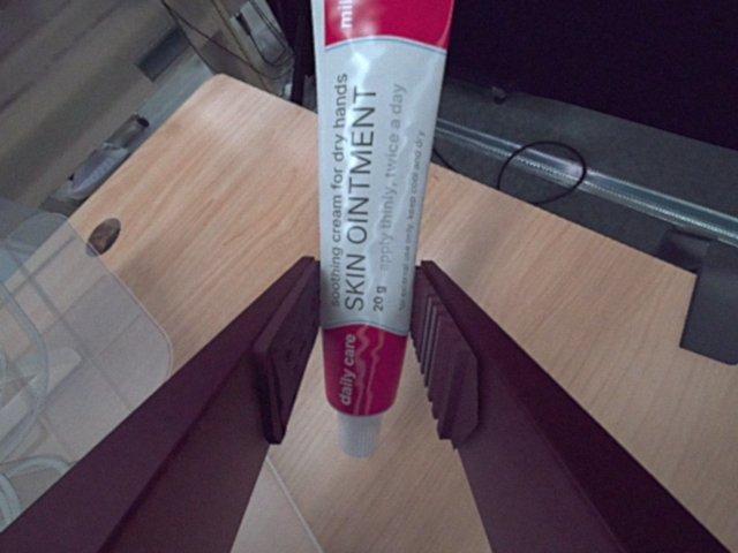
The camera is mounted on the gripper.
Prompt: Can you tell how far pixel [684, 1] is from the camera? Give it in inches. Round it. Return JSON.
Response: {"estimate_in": 22}

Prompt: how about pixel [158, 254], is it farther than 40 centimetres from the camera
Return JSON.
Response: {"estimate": false}

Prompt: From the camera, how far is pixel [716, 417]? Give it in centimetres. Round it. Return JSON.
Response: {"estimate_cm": 11}

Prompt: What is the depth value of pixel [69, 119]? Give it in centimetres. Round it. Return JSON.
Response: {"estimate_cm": 83}

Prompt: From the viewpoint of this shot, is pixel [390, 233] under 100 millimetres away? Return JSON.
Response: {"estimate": true}

